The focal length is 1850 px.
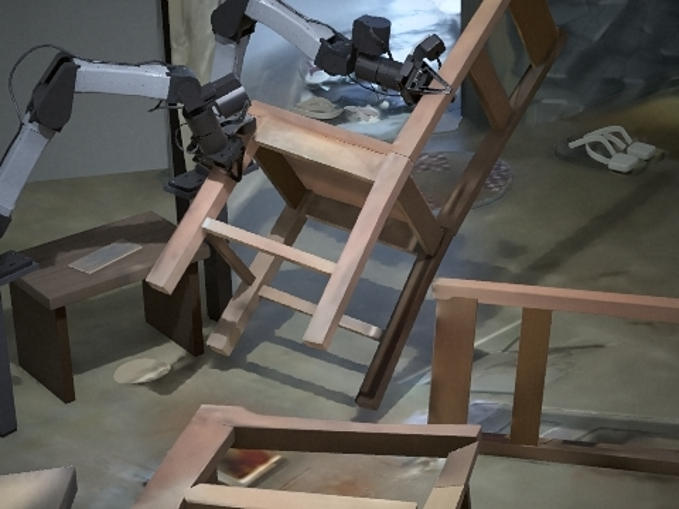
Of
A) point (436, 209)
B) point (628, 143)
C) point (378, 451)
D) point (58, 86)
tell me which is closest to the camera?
point (378, 451)

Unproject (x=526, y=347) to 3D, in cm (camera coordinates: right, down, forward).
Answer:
(35.0, 17.3, 345.4)

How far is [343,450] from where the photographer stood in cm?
276.0

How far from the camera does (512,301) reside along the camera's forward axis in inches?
134.79

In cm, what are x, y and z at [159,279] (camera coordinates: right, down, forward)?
(-34.9, 4.8, 356.4)

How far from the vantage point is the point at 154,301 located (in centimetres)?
403.5

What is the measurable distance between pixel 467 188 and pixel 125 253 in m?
0.72

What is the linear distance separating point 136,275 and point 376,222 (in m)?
0.58

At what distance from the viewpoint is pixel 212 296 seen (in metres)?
4.07

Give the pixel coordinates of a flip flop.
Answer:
(573, 149)

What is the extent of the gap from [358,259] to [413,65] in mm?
404

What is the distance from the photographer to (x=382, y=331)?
3.72 meters

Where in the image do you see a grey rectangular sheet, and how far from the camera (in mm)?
(109, 255), 3809 mm

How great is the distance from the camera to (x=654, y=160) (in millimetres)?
4806

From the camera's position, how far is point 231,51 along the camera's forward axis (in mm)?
3765

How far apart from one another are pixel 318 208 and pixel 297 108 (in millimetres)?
1276

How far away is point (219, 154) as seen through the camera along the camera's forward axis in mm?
3567

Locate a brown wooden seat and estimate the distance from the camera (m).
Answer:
(43, 303), 3.680 m

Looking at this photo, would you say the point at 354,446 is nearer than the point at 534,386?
Yes

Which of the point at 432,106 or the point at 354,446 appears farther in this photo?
the point at 432,106
